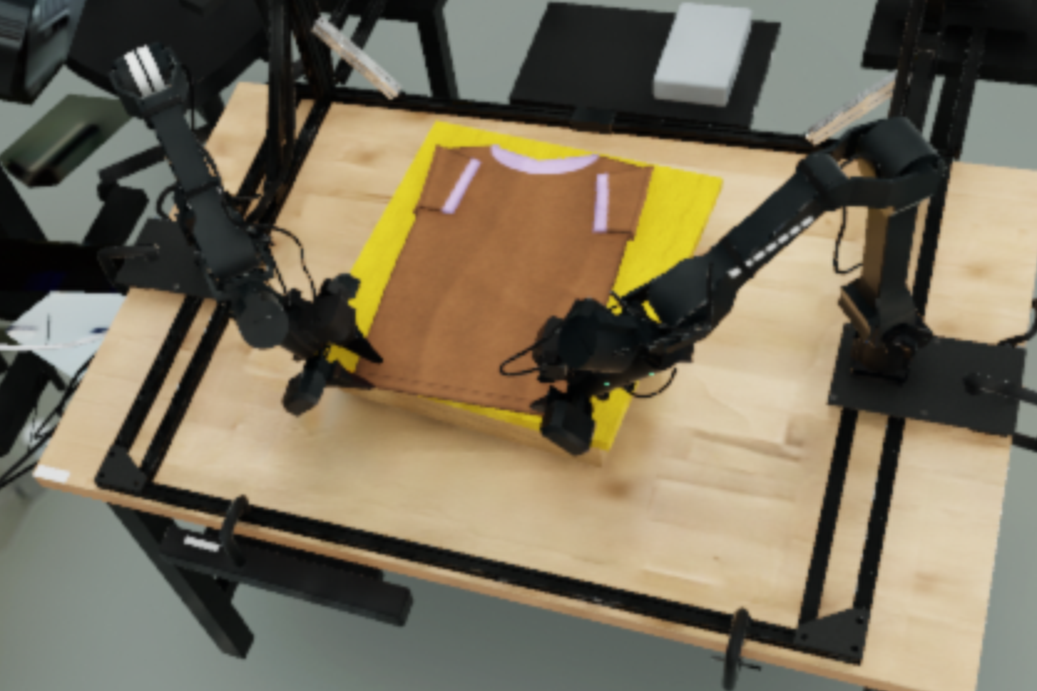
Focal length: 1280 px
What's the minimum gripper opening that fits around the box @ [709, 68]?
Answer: The box @ [709, 68]: about 0.4 ft.
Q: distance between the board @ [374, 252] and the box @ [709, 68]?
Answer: About 2.0 ft, straight-line.
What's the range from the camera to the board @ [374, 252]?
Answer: Close to 5.7 ft.
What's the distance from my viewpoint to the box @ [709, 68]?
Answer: The box @ [709, 68] sits about 6.2 ft away.
